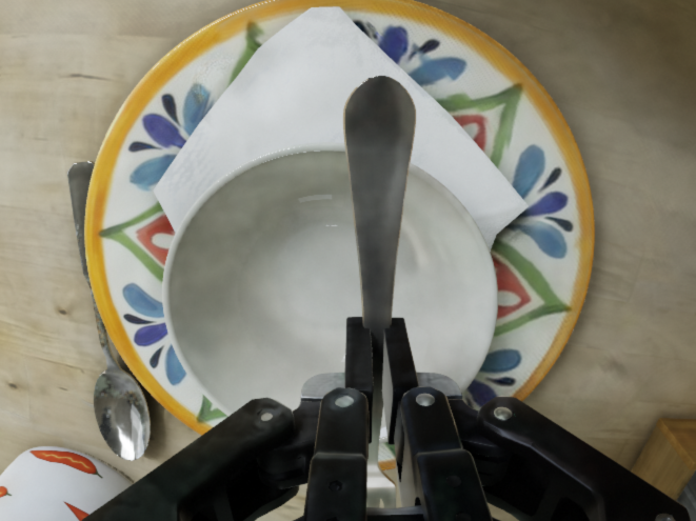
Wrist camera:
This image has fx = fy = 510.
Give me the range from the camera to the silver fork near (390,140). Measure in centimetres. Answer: 14.5 centimetres.
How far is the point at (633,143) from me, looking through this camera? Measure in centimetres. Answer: I'd say 24.6 centimetres.
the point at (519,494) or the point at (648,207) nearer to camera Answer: The point at (519,494).
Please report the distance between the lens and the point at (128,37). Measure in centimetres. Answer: Somewhere near 22.6 centimetres.
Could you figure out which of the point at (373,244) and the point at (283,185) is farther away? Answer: The point at (283,185), I'd say.
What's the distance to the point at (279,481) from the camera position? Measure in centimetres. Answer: The camera is 11.8 centimetres from the point at (279,481).
